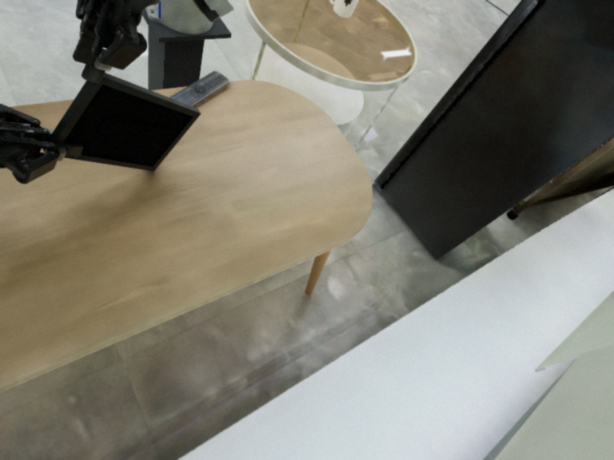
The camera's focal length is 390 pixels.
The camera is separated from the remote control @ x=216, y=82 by 916 mm.
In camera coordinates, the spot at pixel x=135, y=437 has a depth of 887 mm.
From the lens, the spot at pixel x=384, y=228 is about 1476 mm away.
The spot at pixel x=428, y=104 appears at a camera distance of 2036 mm.
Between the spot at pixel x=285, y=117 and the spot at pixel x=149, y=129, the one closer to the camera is the spot at pixel x=149, y=129.
